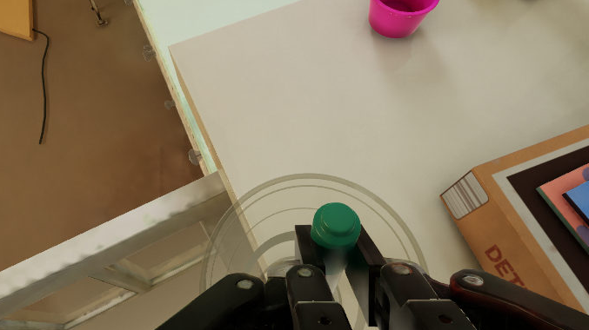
[request] How far is the pink cup located at (390, 15) from the fingertips, broken down into sideways, up-down and forward-back (m)? Tell me briefly.
[reply] Looks like 0.076 meters to the right, 0.117 meters up and 0.170 meters forward.
